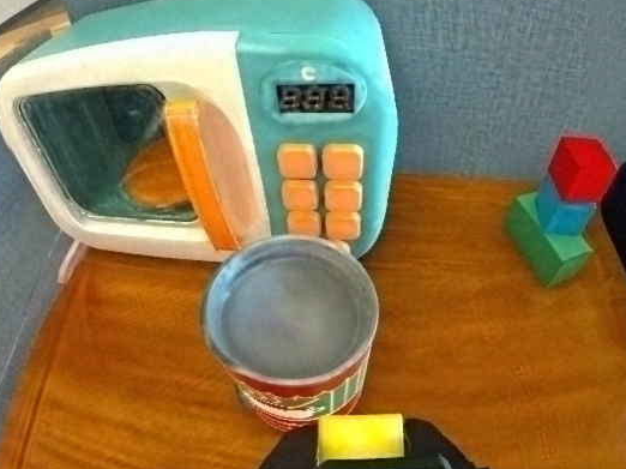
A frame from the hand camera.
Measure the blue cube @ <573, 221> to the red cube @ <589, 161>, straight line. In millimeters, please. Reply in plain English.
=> It's about 44 mm.
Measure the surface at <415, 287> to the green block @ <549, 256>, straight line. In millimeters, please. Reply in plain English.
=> It's about 91 mm.
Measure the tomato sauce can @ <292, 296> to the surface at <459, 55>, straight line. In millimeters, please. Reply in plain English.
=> It's about 191 mm.
